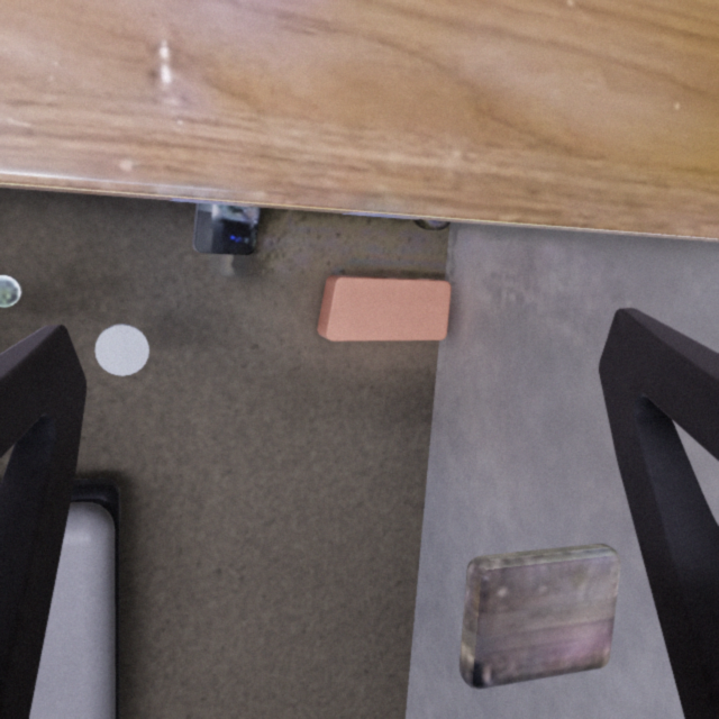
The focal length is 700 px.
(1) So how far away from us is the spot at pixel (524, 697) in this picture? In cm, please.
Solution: 97.2 cm.
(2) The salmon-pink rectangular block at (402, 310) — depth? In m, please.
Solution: 1.144 m.
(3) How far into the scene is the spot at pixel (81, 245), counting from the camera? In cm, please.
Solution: 103.2 cm.
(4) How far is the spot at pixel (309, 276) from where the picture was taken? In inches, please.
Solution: 45.2 in.
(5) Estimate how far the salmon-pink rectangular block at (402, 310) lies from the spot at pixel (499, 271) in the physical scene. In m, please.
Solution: 0.175 m.
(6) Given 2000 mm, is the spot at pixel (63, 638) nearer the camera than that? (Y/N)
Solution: Y.
